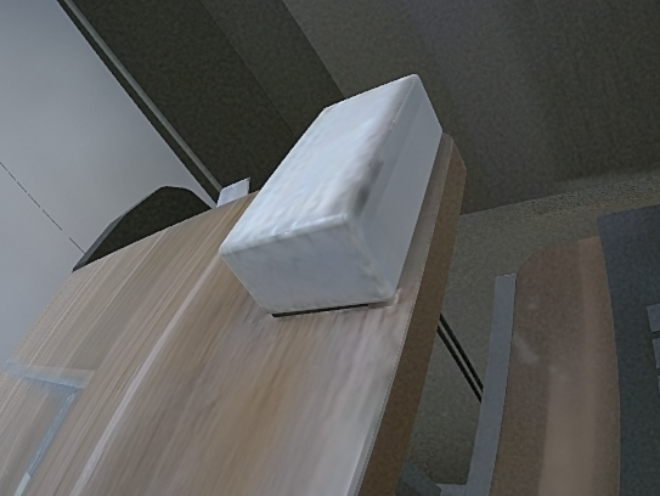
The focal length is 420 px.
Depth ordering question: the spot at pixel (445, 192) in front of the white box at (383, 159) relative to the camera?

No

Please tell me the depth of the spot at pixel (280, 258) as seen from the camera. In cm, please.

16.8 cm

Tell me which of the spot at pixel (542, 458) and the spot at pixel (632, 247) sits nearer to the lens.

The spot at pixel (542, 458)

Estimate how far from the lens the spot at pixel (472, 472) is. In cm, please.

16.8 cm

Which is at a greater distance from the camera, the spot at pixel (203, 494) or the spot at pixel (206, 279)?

The spot at pixel (206, 279)

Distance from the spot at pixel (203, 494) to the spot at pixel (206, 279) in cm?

17.0 cm

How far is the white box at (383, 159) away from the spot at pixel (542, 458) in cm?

15.0 cm

